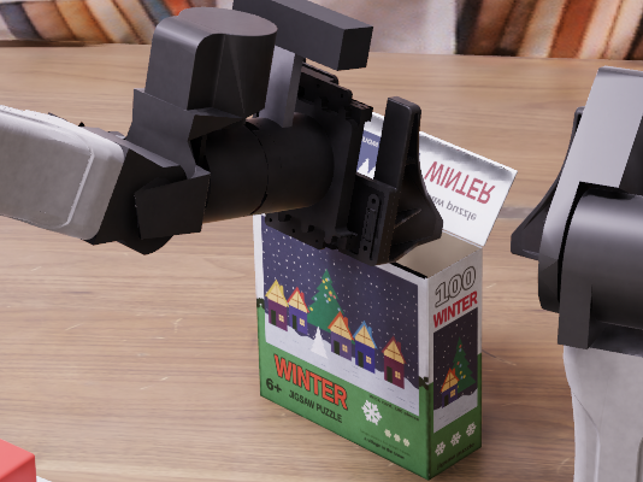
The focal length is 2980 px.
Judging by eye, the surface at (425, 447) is 1.91 m from the camera.
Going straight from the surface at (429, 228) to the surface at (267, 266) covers 0.15 m.
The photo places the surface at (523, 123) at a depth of 2.34 m.
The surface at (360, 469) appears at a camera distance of 1.93 m.
